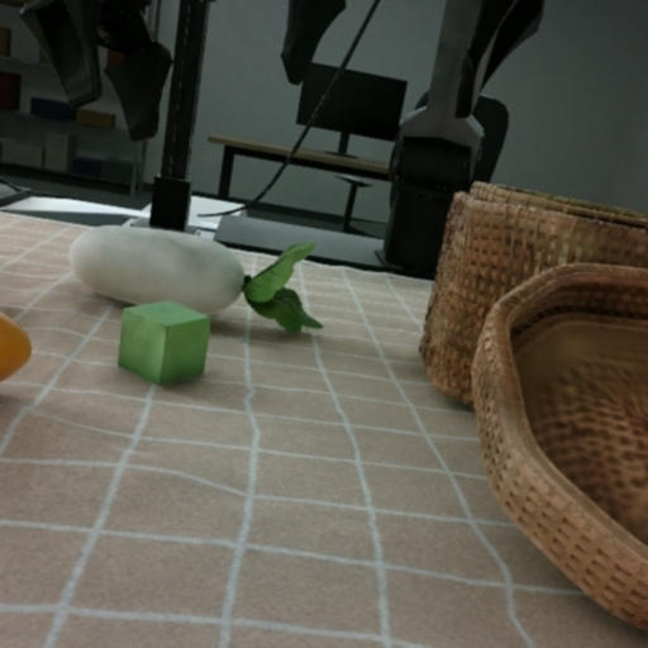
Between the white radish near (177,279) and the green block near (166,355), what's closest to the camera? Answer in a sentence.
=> Pretty sure it's the green block.
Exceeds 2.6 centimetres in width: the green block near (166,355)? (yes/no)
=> Yes.
